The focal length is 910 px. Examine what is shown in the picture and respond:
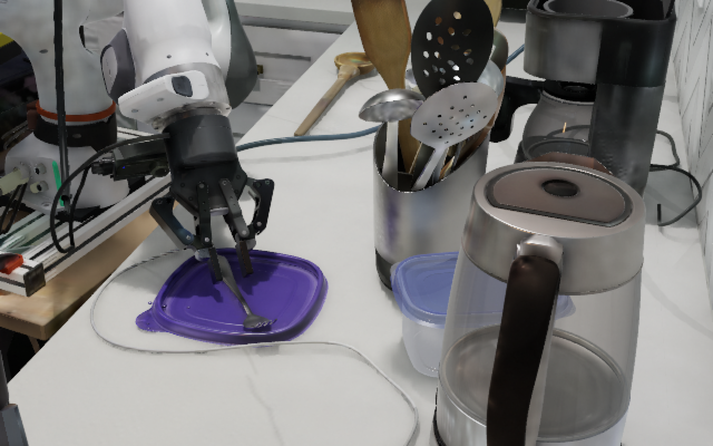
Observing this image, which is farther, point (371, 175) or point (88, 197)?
point (88, 197)

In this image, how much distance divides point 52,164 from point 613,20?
864mm

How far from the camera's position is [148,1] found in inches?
38.48

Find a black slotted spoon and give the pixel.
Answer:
[479, 40]

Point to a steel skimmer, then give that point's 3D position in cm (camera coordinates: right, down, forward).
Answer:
(450, 135), at (8.4, -7.8, 81.5)

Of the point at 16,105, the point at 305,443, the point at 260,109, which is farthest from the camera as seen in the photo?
the point at 260,109

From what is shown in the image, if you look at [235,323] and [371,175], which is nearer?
[235,323]

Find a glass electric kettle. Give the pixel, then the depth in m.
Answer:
(530, 323), 0.580 m

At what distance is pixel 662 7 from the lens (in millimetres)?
1123

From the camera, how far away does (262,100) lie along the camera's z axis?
214.2 centimetres

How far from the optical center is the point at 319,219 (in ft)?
3.697

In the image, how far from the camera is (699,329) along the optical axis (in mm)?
932

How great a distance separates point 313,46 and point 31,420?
139.4 cm

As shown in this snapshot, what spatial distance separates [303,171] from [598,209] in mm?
658

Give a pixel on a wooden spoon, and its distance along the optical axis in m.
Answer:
(353, 67), 1.565 m

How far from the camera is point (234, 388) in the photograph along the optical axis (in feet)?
2.731

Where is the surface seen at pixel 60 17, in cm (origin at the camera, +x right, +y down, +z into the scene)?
(-38.8, -26.9, 119.8)

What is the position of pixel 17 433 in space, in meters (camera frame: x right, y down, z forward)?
(-0.161, 0.100, 0.433)

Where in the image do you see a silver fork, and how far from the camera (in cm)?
(250, 321), 91.7 cm

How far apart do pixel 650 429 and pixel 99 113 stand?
3.157 feet

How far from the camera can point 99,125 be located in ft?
4.657

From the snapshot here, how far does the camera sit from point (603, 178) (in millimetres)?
687

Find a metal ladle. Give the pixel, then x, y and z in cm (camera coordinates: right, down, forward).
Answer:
(386,108), at (2.7, -10.6, 85.0)
